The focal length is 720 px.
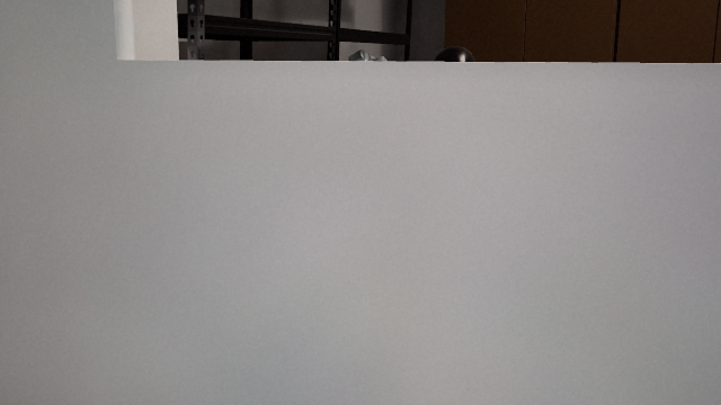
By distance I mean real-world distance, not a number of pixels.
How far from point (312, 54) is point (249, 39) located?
2.329 feet

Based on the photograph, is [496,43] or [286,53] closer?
[286,53]

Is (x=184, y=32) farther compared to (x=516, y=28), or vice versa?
(x=516, y=28)

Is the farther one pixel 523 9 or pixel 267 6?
pixel 523 9

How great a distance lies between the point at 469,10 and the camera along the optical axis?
143.10 inches

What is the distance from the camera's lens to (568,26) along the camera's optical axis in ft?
11.32

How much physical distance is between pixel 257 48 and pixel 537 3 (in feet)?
4.63

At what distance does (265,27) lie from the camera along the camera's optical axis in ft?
7.23

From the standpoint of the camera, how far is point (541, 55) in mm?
3528

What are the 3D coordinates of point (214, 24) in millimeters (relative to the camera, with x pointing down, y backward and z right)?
(-485, -1949, -396)

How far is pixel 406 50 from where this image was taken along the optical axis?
3.52 metres

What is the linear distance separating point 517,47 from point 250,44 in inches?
55.84

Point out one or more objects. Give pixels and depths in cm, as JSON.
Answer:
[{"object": "black metal shelf rack", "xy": [202, 24], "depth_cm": 188.6}]

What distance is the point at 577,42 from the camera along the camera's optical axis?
11.309ft

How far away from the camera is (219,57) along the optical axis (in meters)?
2.80

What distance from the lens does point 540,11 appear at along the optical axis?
11.460ft

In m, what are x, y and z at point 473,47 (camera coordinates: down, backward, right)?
(-0.790, -3.659, 0.577)

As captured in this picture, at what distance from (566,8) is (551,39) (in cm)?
15.9
